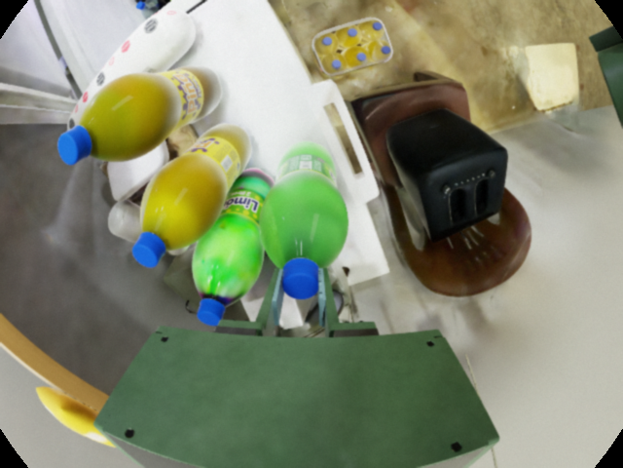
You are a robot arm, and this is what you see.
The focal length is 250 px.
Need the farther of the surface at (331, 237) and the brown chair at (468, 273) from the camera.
brown chair at (468, 273)
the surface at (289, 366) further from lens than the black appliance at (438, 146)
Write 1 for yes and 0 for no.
0
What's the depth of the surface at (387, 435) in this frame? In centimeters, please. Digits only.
6.5
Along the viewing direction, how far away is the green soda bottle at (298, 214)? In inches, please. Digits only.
8.7
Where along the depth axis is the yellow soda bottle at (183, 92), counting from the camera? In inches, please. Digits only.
9.9
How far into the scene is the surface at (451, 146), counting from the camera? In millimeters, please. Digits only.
526
